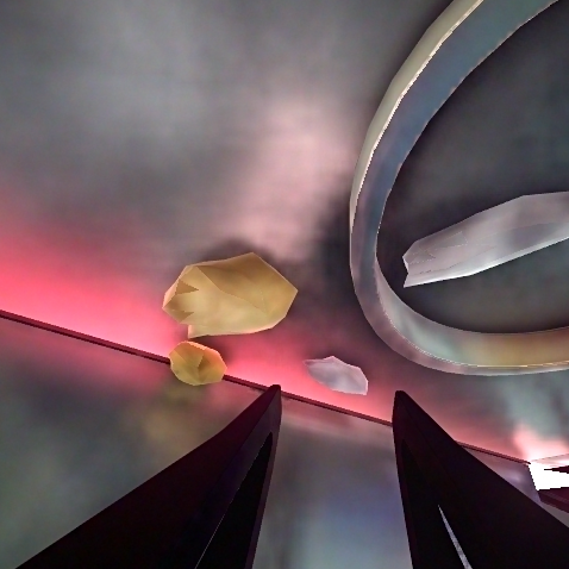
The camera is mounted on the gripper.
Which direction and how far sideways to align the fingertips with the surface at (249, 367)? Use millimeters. 34 to the left
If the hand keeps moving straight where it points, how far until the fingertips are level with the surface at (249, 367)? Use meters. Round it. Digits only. 0.01
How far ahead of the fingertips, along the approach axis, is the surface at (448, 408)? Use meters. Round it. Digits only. 0.02
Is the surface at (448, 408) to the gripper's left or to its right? right
